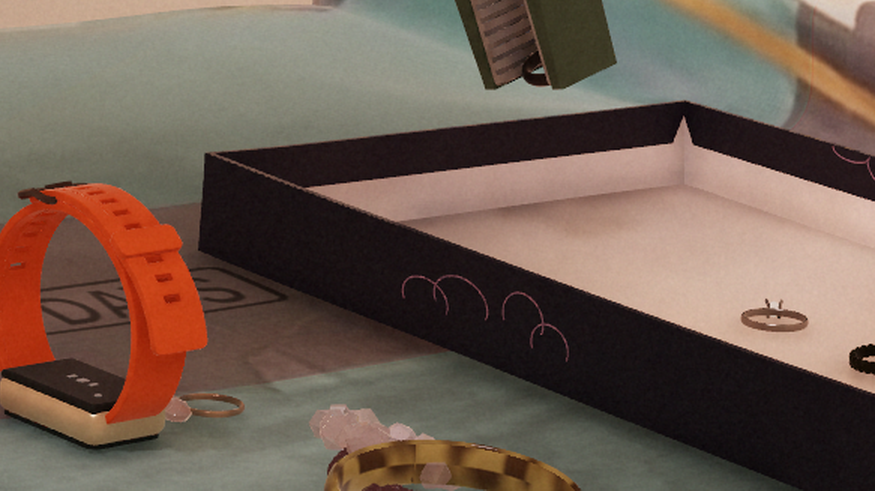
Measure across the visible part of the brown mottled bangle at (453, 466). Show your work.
Real size ≈ 1.1 cm
Edge pixels: (453, 441), (453, 486)
Size in pixels = 486 - 441 = 45 px
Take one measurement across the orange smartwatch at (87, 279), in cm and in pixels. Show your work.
Real size ≈ 6.9 cm
Edge pixels: (71, 180), (116, 445)
Size in pixels = sqrt((116 - 71)^2 + (445 - 180)^2) = 269 px
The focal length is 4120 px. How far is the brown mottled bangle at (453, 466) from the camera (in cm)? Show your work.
Distance = focal length * real size / size in pixels = 4120 * 1.1 / 45 = 100.7 cm
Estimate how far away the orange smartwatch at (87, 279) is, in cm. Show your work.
Distance = focal length * real size / size in pixels = 4120 * 6.9 / 269 = 105.7 cm
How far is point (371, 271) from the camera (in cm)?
117.4
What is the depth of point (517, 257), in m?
1.252
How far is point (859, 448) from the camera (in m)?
1.017
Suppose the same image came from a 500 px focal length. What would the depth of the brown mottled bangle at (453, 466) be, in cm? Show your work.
Distance = focal length * real size / size in pixels = 500 * 1.1 / 45 = 12.2 cm
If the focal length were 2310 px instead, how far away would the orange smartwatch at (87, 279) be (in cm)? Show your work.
Distance = focal length * real size / size in pixels = 2310 * 6.9 / 269 = 59.3 cm
